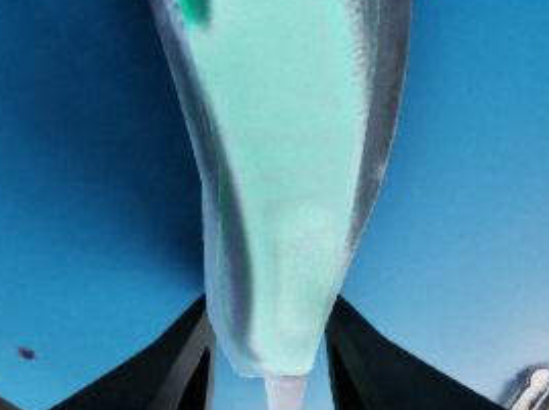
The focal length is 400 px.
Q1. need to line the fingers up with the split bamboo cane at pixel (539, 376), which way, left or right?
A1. Right

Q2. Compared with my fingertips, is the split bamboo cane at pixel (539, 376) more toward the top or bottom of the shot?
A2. Bottom

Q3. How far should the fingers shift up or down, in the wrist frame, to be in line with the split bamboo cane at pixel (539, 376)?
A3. Down by 9.3 centimeters

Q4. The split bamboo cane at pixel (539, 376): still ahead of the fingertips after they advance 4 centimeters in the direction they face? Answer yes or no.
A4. No

